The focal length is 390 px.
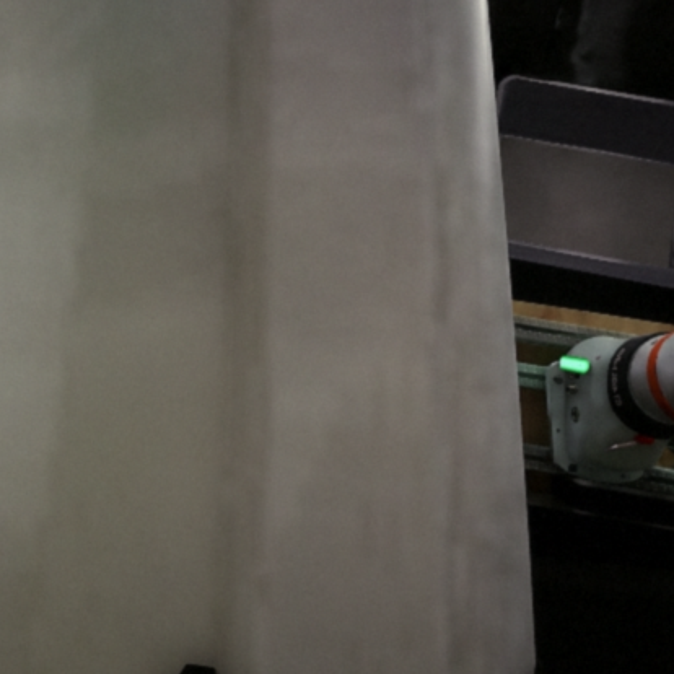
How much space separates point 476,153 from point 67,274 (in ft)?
0.344

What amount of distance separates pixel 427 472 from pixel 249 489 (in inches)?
1.42

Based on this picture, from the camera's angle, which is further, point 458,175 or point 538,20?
point 538,20

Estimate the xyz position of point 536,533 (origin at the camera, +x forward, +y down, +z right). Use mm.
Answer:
(507, 268, 272)

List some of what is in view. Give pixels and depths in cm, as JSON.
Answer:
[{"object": "storage box", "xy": [627, 165], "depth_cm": 95.7}]

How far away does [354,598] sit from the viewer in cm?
7.3

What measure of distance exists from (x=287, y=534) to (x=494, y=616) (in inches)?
1.66

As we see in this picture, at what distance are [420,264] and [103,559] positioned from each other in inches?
3.81

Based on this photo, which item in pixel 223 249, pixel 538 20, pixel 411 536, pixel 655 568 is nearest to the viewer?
pixel 411 536

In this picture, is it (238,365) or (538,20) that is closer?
(238,365)

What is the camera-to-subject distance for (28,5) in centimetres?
12.1

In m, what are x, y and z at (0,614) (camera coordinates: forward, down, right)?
(0.096, 0.065, -0.078)

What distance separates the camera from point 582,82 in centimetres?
86.1

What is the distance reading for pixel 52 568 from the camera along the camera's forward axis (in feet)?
0.312

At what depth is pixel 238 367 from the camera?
0.289 feet

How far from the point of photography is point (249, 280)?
0.088 metres

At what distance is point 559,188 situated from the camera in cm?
96.6

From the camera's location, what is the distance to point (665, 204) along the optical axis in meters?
0.937
